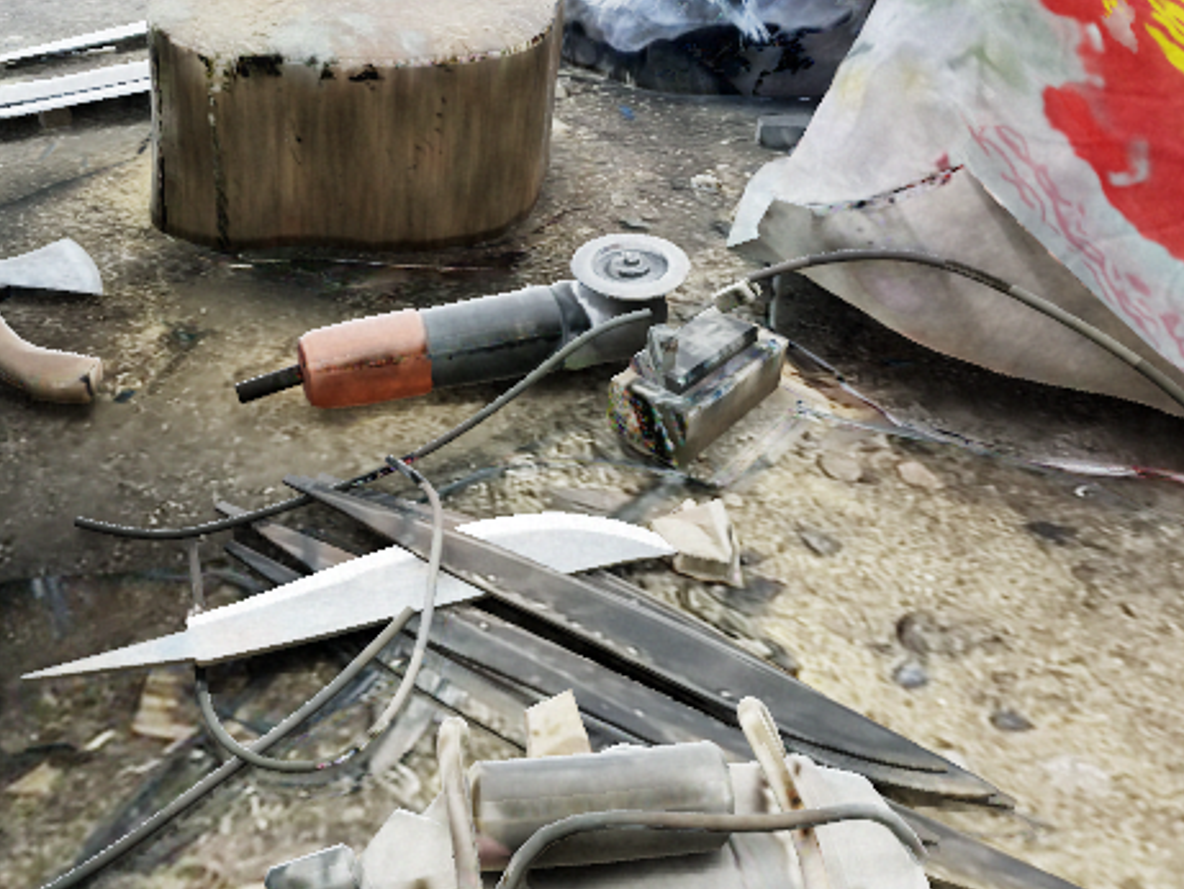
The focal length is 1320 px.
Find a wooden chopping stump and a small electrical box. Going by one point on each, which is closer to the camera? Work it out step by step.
Wooden chopping stump: at (348, 83), depth ≈ 94.9 cm
Small electrical box: at (687, 394), depth ≈ 82.1 cm
Depths: 82.1 < 94.9
Answer: small electrical box
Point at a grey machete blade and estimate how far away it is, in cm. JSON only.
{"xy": [224, 633], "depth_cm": 67.8}
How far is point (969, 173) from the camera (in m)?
0.790
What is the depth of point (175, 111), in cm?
98.0
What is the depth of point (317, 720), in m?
0.660
